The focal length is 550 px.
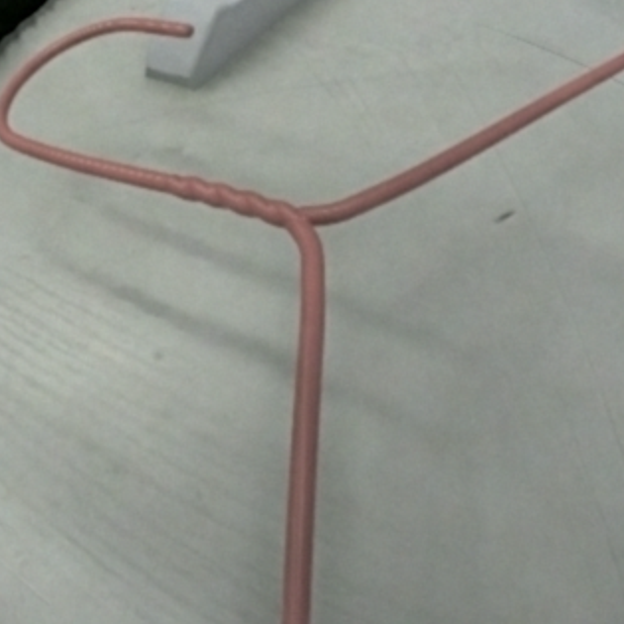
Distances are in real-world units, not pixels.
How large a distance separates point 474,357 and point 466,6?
18.3 centimetres

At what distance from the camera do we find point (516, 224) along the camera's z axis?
0.527 ft

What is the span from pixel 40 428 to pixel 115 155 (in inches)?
3.89

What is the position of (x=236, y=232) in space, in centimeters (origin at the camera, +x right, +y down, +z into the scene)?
(-2.2, -2.4, 16.2)

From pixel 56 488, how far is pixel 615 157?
0.21 meters

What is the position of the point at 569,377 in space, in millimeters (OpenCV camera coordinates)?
(69, 16, 135)

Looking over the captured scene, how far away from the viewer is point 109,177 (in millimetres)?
109

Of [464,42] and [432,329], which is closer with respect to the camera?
[432,329]

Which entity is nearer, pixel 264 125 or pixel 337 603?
pixel 337 603

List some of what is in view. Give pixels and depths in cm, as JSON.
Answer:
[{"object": "pink hanger", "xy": [294, 617], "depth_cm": 6.5}]

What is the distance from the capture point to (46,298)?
0.15 m

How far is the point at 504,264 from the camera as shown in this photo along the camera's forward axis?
153mm

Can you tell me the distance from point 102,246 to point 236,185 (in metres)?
0.05

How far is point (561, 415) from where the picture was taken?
130 mm

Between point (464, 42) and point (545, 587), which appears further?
point (464, 42)

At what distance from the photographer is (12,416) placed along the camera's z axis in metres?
0.14

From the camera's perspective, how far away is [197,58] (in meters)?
0.19

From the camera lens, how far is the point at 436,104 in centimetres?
18.9
